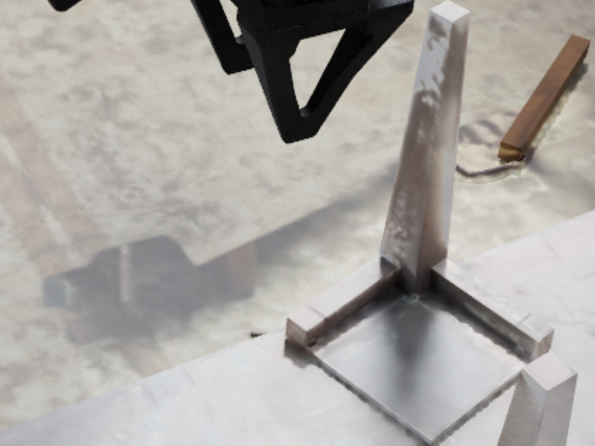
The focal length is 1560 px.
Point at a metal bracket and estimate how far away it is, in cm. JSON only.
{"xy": [540, 397], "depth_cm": 64.0}
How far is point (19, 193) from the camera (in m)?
2.289
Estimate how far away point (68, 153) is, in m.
2.366
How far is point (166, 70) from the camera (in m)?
2.546
